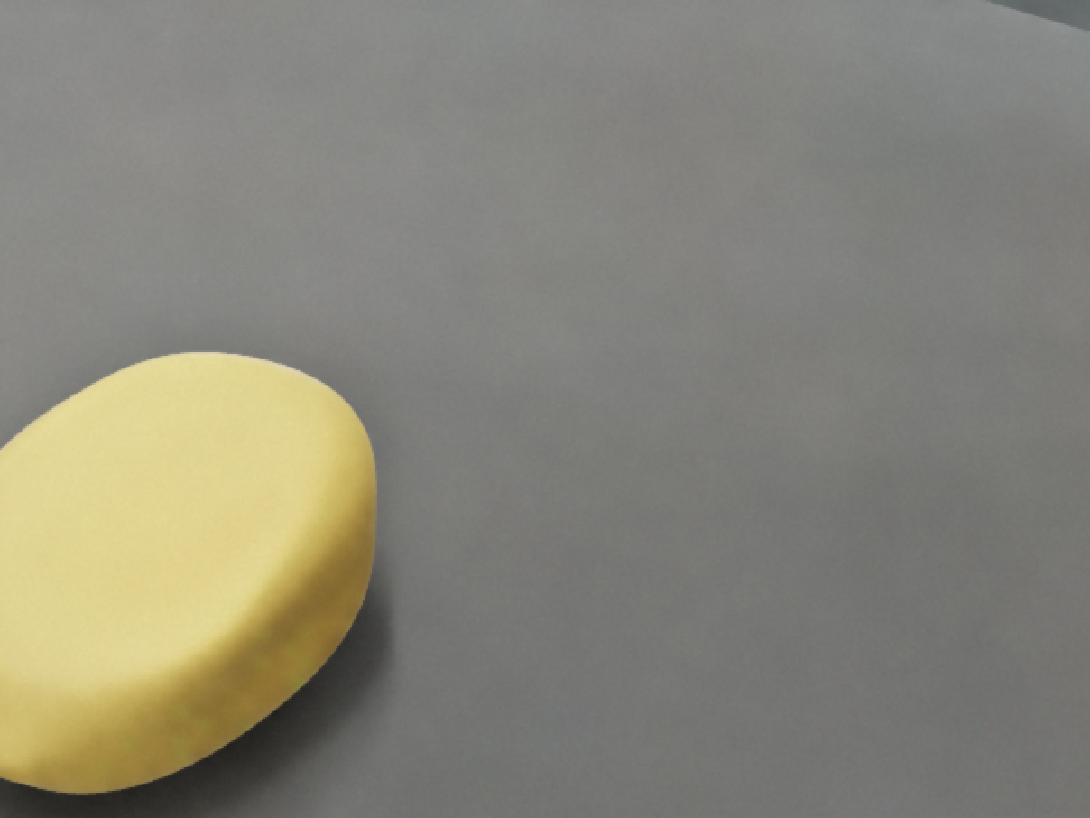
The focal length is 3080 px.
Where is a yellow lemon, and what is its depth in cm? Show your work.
Location: (44, 661)
Edges: (48, 411), (256, 723)
Size in pixels = √((256 − 48)² + (723 − 411)²) = 375 px
Physical size ≈ 5.5 cm
Distance from the camera = focal length × physical size / size in pixels = 3080 × 5.5 / 375 = 45.2 cm
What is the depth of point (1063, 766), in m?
0.518
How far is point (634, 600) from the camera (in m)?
0.511
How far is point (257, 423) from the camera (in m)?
0.454
